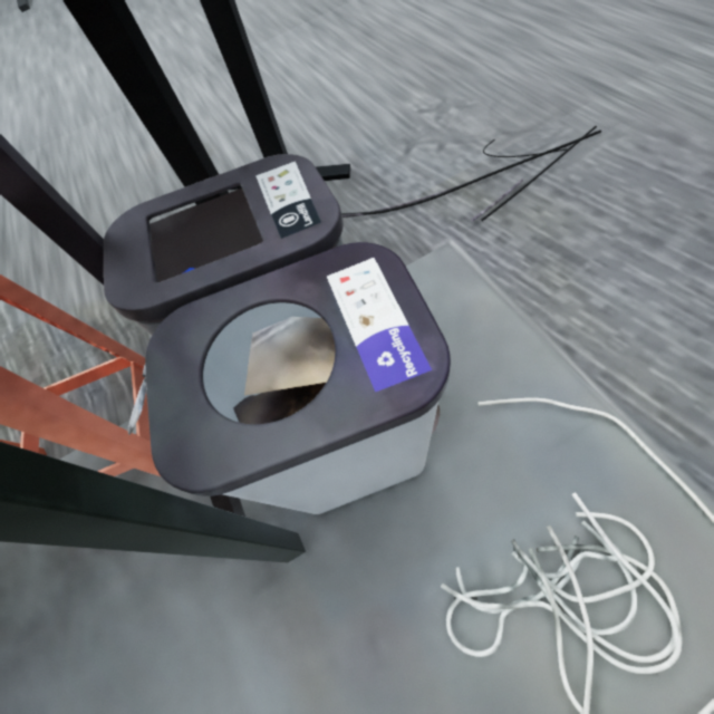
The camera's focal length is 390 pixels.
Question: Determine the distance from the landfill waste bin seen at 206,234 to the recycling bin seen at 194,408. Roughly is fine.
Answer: 0.48m.

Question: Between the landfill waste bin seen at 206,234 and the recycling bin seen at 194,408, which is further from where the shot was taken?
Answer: The landfill waste bin.

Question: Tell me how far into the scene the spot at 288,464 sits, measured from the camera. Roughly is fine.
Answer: 0.47m.

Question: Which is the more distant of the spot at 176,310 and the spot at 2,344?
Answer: The spot at 2,344.

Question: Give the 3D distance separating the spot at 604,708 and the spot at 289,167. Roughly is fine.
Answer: 1.15m.

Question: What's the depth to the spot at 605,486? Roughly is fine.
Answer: 0.88m.

